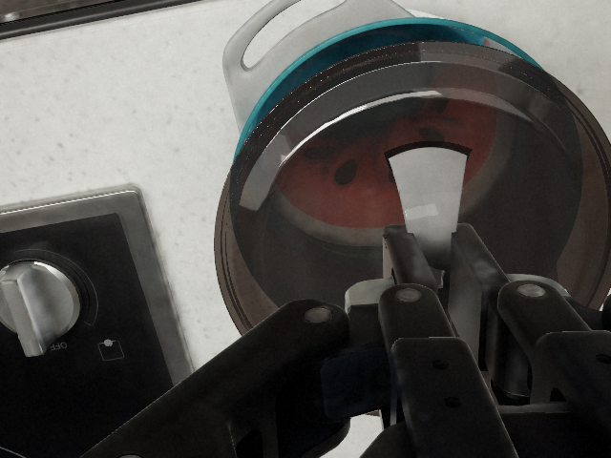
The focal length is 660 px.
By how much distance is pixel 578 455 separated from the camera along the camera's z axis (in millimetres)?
89

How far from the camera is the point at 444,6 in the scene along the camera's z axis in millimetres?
266

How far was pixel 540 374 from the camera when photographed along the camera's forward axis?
0.108 meters

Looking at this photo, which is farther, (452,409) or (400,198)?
(400,198)

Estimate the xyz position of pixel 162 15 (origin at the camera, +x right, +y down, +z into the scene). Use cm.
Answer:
(-5.8, -8.6, 26.6)

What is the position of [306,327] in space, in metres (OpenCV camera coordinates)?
(0.000, 0.018, 0.118)

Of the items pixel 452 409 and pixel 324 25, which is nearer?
pixel 452 409

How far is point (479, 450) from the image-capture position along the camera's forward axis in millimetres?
82

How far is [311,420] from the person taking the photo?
4.96 inches

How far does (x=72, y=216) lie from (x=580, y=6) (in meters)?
0.233

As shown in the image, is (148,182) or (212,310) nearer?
(148,182)

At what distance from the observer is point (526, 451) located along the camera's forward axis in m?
0.090

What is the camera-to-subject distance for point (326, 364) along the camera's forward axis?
0.120 meters

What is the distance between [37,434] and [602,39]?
0.328m

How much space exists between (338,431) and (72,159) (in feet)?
0.684

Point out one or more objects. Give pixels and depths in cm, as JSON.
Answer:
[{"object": "stove knob", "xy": [31, 287], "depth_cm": 29.5}]

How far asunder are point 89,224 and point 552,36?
0.215 m

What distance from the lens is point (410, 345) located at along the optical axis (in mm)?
103
